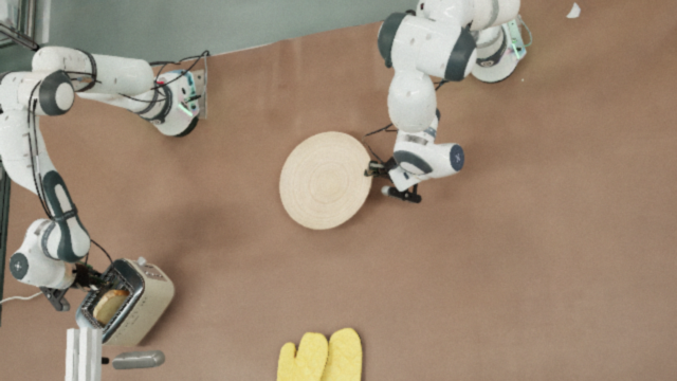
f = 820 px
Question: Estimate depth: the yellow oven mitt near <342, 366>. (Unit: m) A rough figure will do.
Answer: 2.3

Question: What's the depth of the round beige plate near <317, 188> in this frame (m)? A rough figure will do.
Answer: 2.5

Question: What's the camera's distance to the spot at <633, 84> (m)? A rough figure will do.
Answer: 2.2

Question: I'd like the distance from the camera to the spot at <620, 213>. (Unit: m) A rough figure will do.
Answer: 2.1

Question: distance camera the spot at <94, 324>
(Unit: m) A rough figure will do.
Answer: 2.4

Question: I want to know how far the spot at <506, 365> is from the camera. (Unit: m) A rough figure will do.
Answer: 2.2

